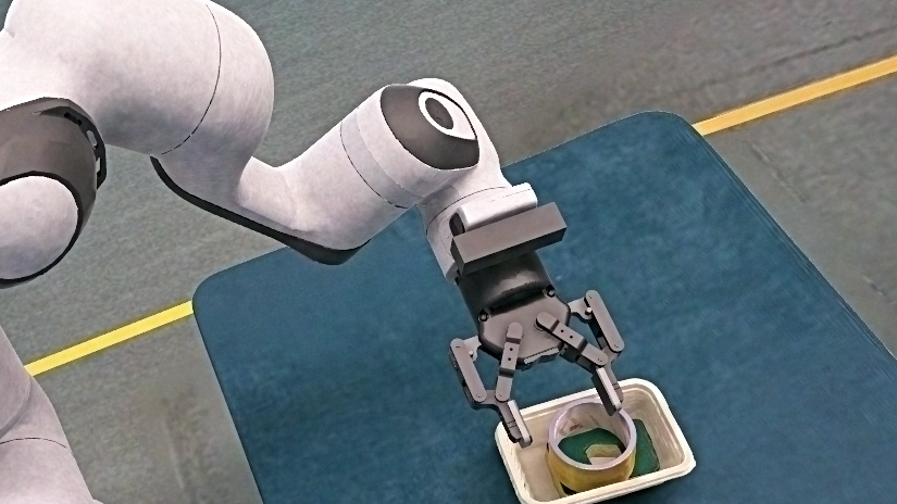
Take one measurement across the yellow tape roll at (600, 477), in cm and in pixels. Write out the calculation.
Real span ~ 8.7 cm
Edge pixels: (549, 445), (636, 445)
Span in pixels = 636 - 549 = 87 px
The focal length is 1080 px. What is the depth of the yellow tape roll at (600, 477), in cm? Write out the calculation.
Depth = focal length * real span / span in pixels = 1080 * 8.7 / 87 = 108.0 cm
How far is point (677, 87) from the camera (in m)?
2.571
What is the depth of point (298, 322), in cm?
138.6
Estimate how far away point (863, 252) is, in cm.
220.0
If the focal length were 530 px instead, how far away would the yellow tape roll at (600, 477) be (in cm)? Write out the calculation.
Depth = focal length * real span / span in pixels = 530 * 8.7 / 87 = 53.0 cm
